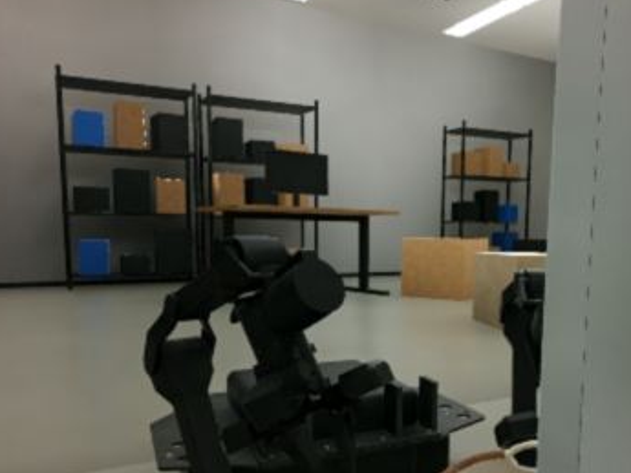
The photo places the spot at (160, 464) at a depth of 0.874 metres.
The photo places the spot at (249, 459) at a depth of 0.880 metres.
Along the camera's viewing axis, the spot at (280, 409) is 0.513 metres out.
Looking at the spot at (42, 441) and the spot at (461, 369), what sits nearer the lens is the spot at (42, 441).
